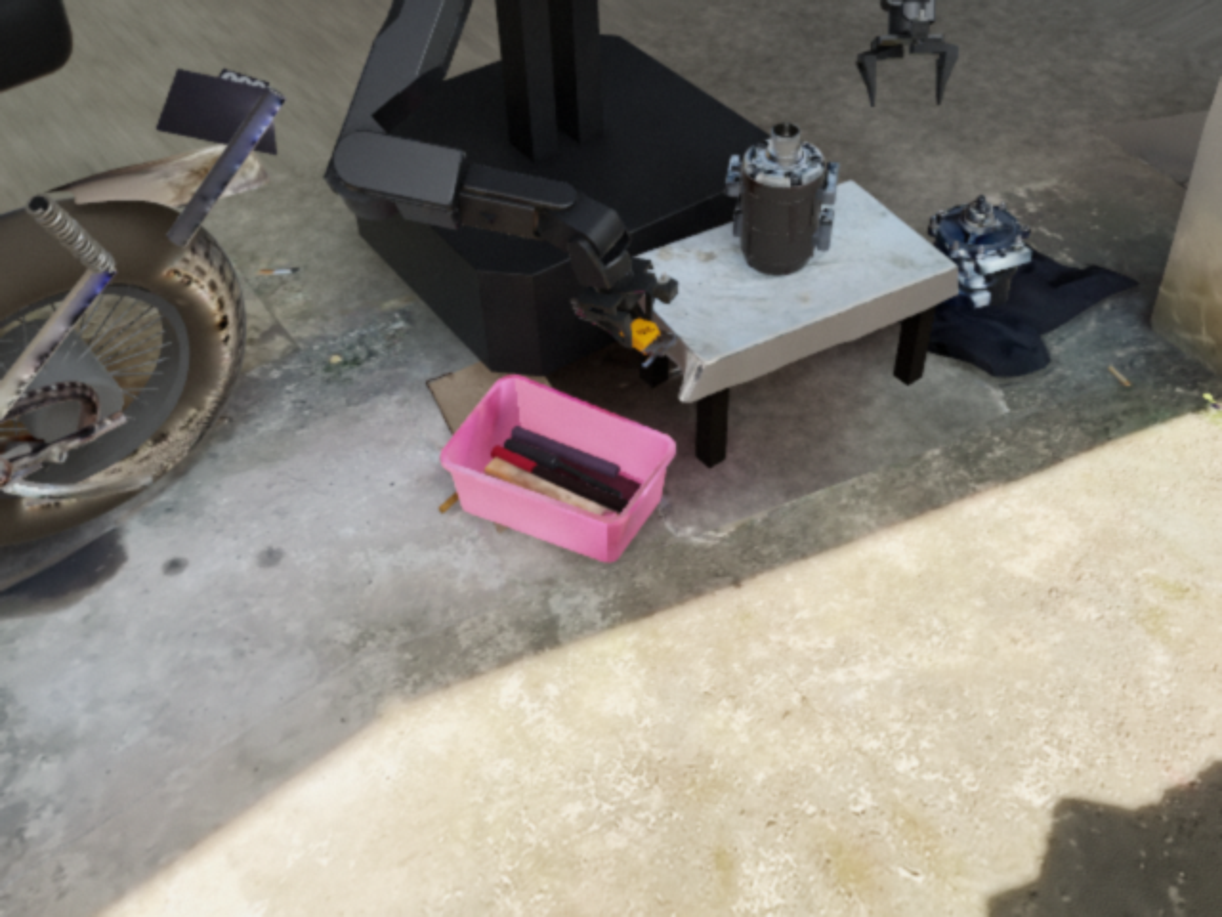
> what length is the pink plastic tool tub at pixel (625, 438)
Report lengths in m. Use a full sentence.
Lengthwise, the pink plastic tool tub at pixel (625, 438) comes in at around 0.31 m.
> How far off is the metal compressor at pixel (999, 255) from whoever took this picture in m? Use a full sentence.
The distance from the camera to the metal compressor at pixel (999, 255) is 2.08 m.
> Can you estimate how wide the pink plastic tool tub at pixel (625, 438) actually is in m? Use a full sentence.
The width of the pink plastic tool tub at pixel (625, 438) is 0.22 m.
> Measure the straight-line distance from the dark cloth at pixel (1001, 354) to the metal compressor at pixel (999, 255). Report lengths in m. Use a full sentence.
The straight-line distance between the dark cloth at pixel (1001, 354) and the metal compressor at pixel (999, 255) is 0.16 m.
